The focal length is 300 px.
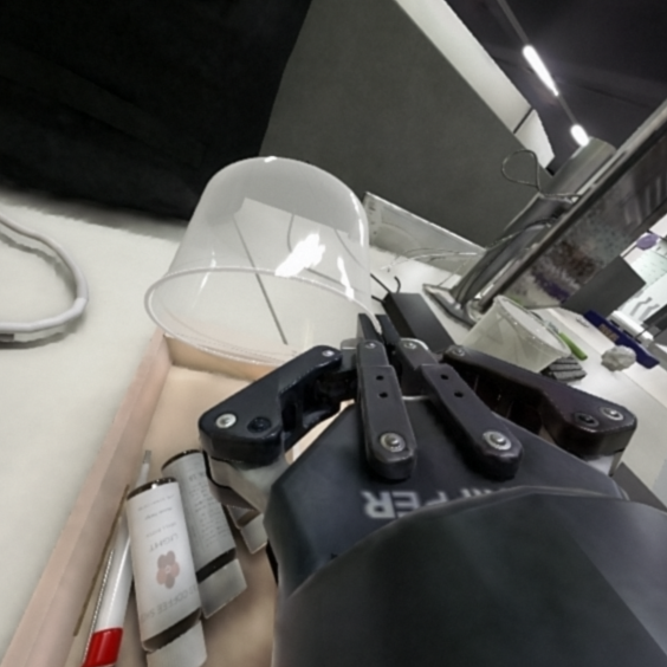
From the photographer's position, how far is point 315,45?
18.81 inches

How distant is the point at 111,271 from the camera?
291 mm

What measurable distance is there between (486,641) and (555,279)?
76.1 centimetres

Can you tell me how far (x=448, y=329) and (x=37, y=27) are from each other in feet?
2.227

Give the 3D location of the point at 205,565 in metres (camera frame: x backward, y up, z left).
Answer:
(-0.157, -0.113, 0.063)

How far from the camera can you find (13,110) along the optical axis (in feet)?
0.868

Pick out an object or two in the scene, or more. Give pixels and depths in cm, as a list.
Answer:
- clear plastic cup [248,269]: 10.5 cm
- small bottle [176,580]: 14.4 cm
- crumpled whitish ball [614,355]: 113.7 cm

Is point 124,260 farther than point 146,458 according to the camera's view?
Yes

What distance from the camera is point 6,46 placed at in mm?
245

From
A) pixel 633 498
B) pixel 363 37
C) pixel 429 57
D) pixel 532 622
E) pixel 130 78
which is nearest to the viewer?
pixel 532 622

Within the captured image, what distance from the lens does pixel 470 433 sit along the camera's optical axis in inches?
3.02

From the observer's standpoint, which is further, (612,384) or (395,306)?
(612,384)

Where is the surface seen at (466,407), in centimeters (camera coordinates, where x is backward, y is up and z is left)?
(-8.6, -2.0, -3.7)

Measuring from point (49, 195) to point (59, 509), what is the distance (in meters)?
0.332

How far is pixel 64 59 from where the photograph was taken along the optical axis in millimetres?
264

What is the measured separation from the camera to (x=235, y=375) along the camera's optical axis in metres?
0.275

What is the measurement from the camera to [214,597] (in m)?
0.152

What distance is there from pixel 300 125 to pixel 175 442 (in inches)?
23.00
